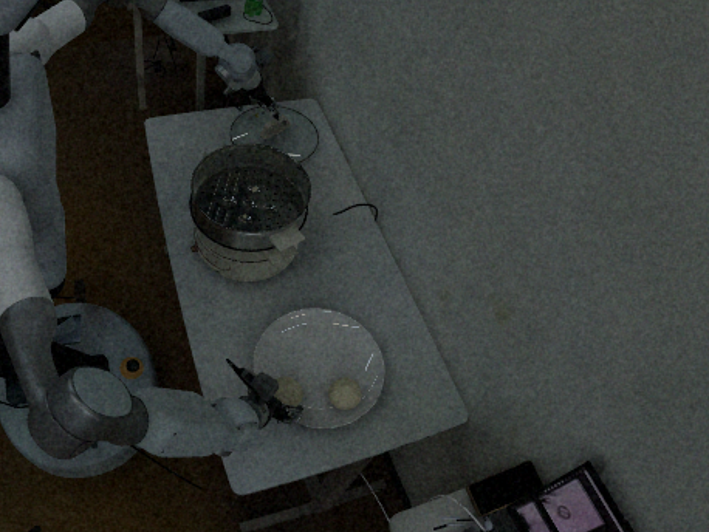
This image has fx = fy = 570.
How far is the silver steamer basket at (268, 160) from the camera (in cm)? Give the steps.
True span ≈ 30.1 cm
Edges: (192, 193), (309, 199)
Apparent span = √((309 - 192)² + (199 - 193)²) = 117 px
Distance = focal length · true span / apparent span = 570 · 30.1 / 117 = 146.6 cm
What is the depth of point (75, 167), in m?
2.45
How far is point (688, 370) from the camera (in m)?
0.74
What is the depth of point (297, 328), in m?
1.39
